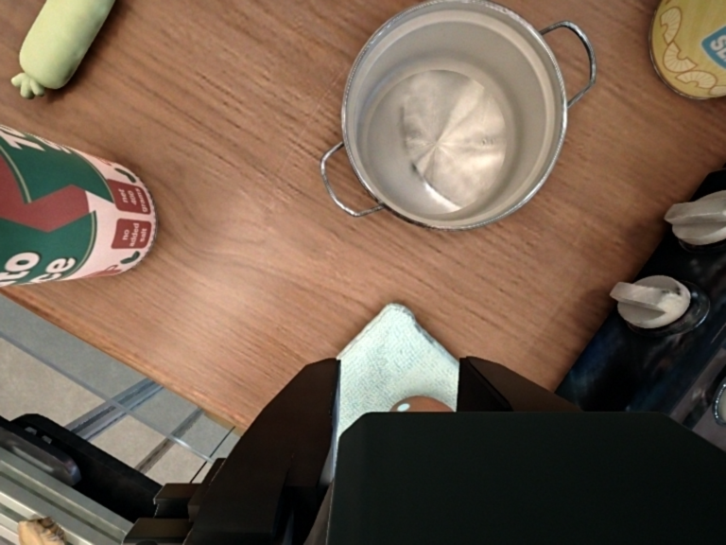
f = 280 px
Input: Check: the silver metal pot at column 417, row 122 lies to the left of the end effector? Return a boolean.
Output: false
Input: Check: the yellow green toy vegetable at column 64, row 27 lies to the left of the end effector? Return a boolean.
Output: true
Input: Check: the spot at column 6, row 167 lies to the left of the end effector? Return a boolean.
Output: true
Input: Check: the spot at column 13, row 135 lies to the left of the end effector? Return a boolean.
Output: true
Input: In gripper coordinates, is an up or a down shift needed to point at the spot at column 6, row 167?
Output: up
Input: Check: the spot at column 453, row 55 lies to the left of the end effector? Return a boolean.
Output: false
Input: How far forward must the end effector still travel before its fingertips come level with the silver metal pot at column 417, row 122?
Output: 8.2 centimetres
